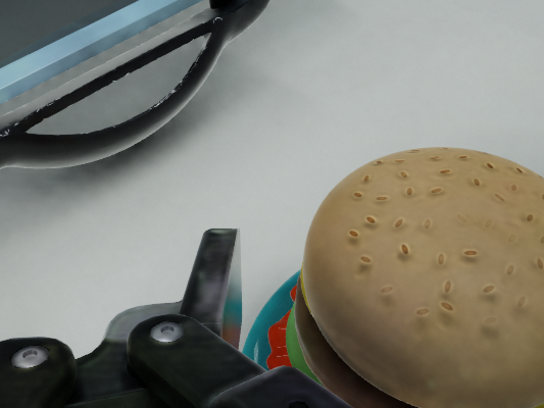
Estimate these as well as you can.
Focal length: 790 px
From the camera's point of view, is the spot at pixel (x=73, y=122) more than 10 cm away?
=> Yes
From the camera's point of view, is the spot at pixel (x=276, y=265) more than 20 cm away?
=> Yes
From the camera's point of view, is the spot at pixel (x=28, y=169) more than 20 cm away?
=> Yes
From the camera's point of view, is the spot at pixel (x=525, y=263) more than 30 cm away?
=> No
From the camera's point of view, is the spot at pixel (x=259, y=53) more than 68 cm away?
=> No
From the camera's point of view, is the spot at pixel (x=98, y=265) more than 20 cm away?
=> Yes
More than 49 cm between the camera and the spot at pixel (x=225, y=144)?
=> No
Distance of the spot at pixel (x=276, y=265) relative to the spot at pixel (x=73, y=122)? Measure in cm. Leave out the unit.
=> 10.2
